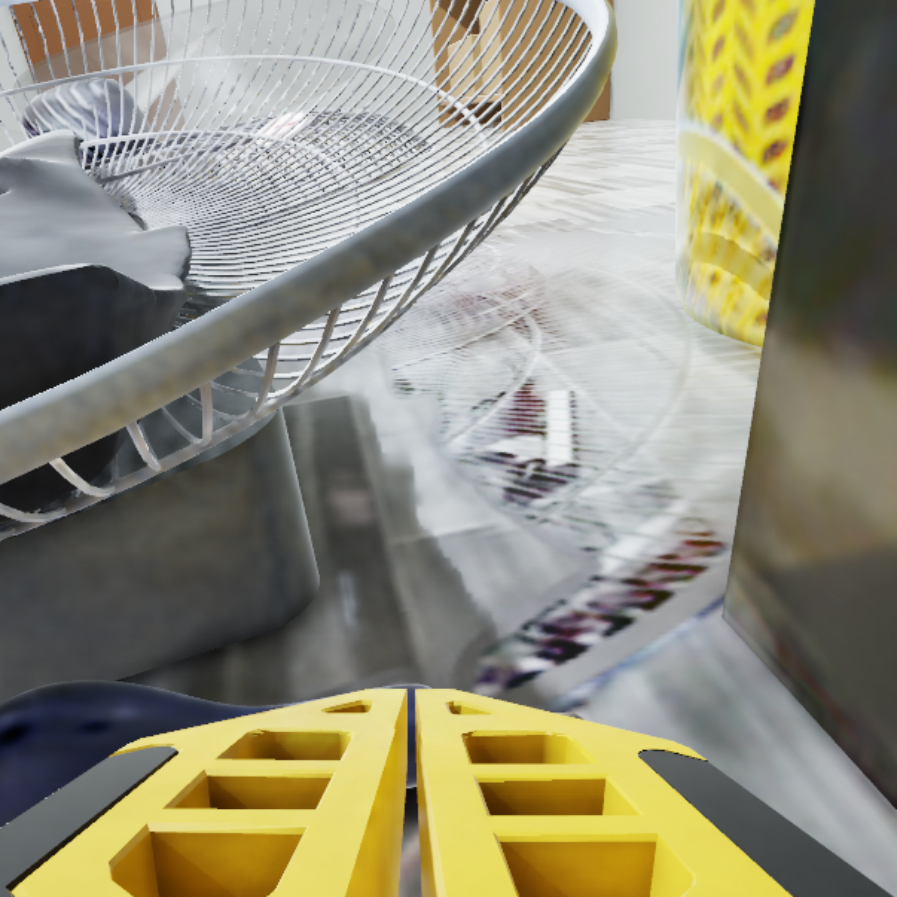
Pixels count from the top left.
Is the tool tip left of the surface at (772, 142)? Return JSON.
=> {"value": true}
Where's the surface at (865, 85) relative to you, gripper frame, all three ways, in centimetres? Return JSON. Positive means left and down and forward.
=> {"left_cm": -6.8, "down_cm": -8.6, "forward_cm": 3.4}
